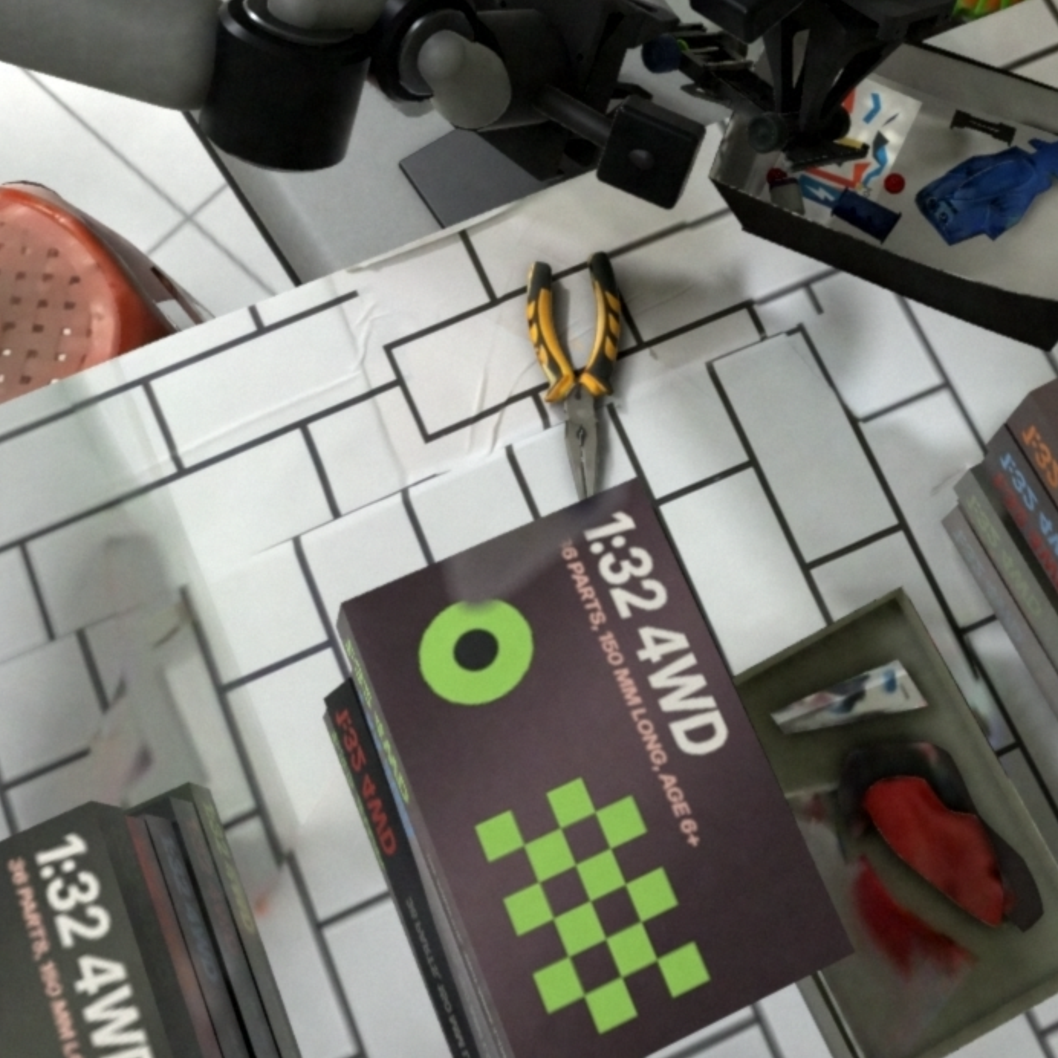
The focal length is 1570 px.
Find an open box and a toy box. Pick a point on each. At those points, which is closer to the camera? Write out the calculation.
Open box: at (1008, 291), depth ≈ 92.0 cm
Toy box: at (702, 896), depth ≈ 61.0 cm
Depths: 61.0 < 92.0
Closer to the camera: toy box
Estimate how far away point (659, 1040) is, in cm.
59.2
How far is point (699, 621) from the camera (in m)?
0.648
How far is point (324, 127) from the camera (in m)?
0.662
